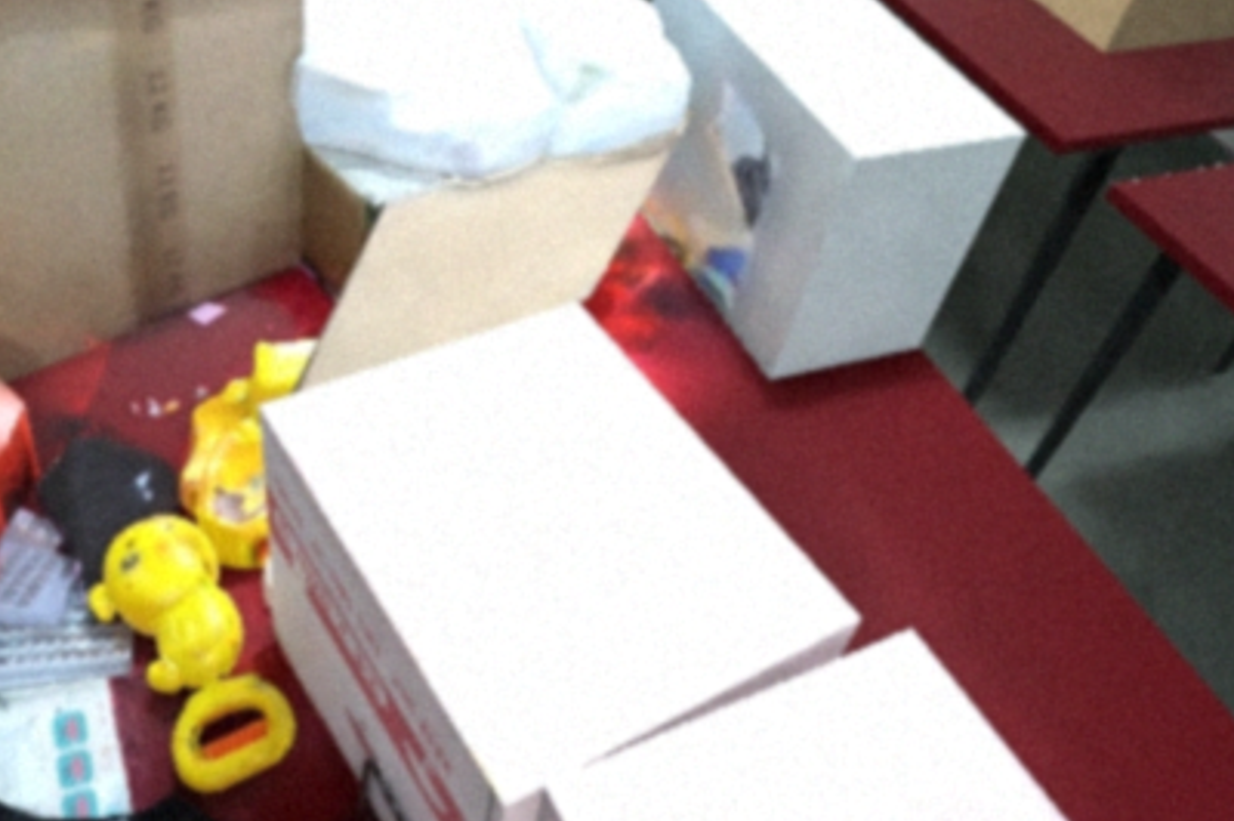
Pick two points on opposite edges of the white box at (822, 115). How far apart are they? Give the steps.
Real size ≈ 35.2 cm
Opposite edges: (688, 269), (903, 25)
Apparent size = √((903 - 688)² + (269 - 25)²) = 325 px
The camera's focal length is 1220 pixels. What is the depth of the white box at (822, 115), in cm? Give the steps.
Distance from the camera = focal length × real size / apparent size = 1220 × 35.2 / 325 = 132.1 cm
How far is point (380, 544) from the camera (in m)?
0.75
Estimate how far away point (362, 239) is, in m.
1.22
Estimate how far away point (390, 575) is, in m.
0.73
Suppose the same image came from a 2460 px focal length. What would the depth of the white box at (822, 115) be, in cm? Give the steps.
Distance from the camera = focal length × real size / apparent size = 2460 × 35.2 / 325 = 266.4 cm
